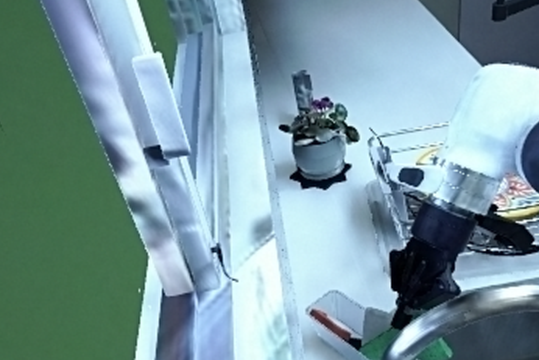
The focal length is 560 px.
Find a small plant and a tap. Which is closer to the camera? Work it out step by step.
Small plant: at (323, 161), depth ≈ 124.9 cm
Tap: at (535, 296), depth ≈ 45.6 cm
Compare the depths: 45.6 < 124.9
Closer to the camera: tap
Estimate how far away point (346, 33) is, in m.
1.985
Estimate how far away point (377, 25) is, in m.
1.990
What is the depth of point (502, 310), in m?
0.460
